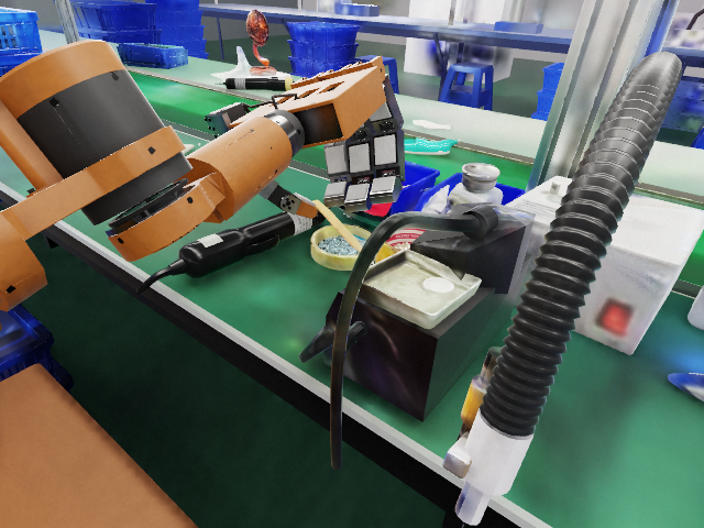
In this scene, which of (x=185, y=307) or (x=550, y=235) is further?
(x=185, y=307)

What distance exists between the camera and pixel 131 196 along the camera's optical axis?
22.8 centimetres

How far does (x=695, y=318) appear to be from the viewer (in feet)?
1.43

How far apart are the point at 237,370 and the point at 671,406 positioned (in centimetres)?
119.1

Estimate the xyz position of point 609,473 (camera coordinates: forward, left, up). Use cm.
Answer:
(30.3, -18.3, -14.8)

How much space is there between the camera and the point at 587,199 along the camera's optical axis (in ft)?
0.63

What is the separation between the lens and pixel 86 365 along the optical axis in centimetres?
133.9

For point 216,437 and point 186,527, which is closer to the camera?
point 186,527

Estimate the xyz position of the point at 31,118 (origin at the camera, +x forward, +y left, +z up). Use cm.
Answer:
(20.9, 15.6, 7.1)

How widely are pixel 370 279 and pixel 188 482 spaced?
3.182ft

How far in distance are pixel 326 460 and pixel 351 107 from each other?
38.08 inches

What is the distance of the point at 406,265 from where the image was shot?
353 mm

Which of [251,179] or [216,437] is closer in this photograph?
[251,179]

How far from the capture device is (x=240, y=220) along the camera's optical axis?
0.61 m

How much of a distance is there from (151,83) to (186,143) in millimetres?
690

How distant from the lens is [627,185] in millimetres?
195

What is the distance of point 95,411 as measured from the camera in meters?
1.20
